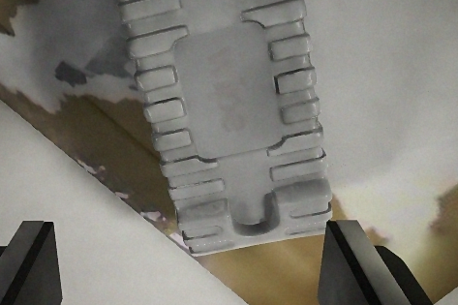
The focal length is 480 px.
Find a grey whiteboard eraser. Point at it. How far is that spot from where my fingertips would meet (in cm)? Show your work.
Where the fingertips would meet: pixel (190, 252), depth ~ 12.1 cm
Grey whiteboard eraser: pixel (226, 110), depth ~ 15.2 cm
Ahead = object depth - fingertip depth = 15.2 - 12.1 = 3.1 cm
Right of the fingertips ~ 1.1 cm
Down from the fingertips ~ -3.8 cm
Total distance = sqrt(ahead**2 + right**2 + down**2) = sqrt(3.1**2 + 1.1**2 + (-3.8)**2) = 5.0 cm
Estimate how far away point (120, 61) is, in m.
0.20
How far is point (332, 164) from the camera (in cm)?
21.6
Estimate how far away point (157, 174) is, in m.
0.22
